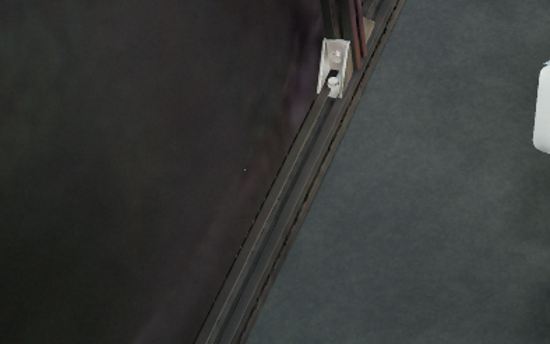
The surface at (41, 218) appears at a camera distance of 526 mm.
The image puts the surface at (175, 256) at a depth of 672 mm.
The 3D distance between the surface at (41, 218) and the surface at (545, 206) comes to 326 mm.
